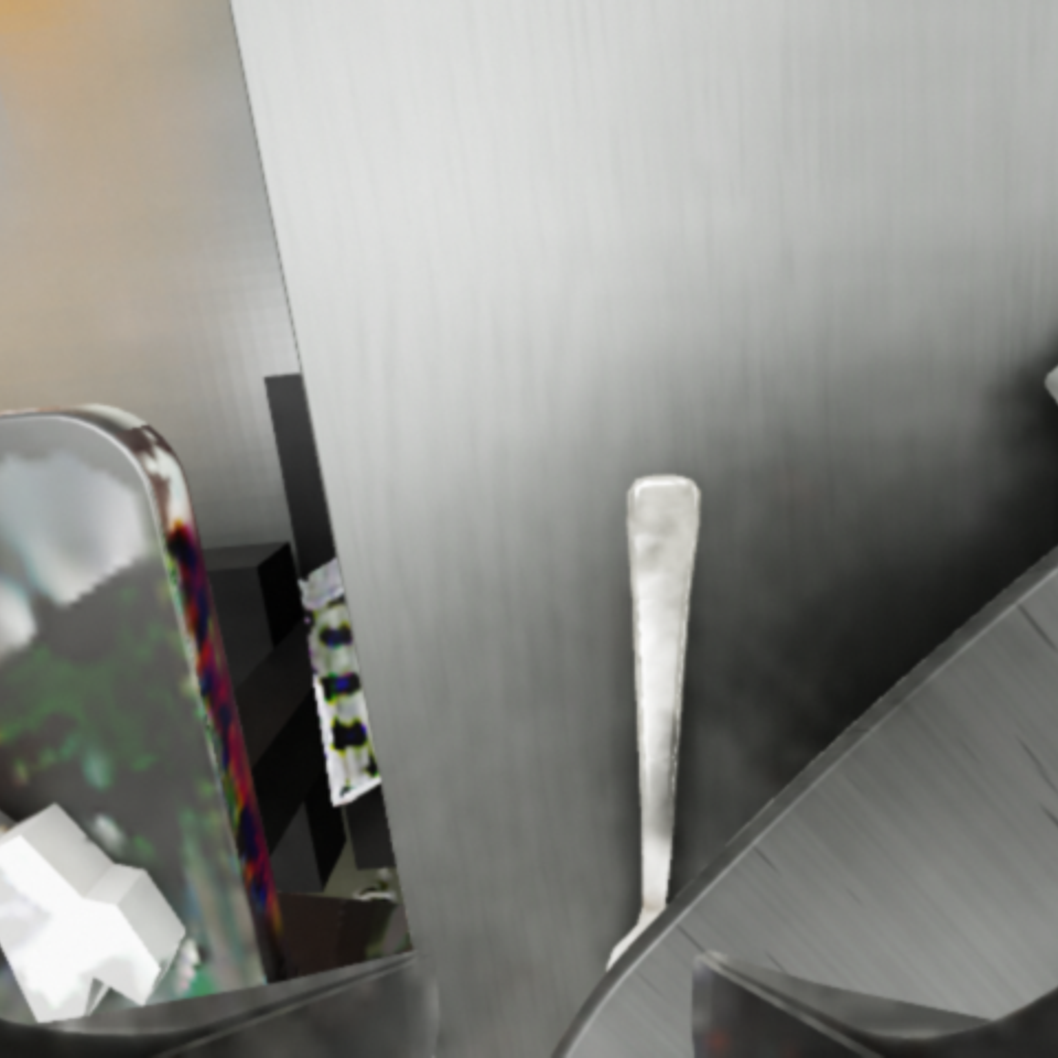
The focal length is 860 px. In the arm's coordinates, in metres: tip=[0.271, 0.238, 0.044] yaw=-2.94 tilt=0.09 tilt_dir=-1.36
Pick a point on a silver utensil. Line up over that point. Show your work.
Silver utensil: at (662, 578)
Where the gripper would land: (581, 647)
Error right in the image ≈ 0.019 m
Error up in the image ≈ 0.019 m
Image right, in the arm's axes = (cos(yaw), sin(yaw)) = (cos(-2.94), sin(-2.94)) = (-0.980, -0.200)
Image up, in the arm's axes = (-sin(yaw), cos(yaw)) = (0.200, -0.980)
Move = error right · image right + error up · image up = 0.019 · (-0.980, -0.200) + 0.019 · (0.200, -0.980) = (-0.015, -0.022) m
Target = tip + move = (0.271, 0.238) + (-0.015, -0.022) = (0.256, 0.216) m
Distance to move = √((-0.015)² + (-0.022)²) = 0.027 m
Lined up to begin with (within 0.02 m)? 0.027 ≥ 0.02, so no
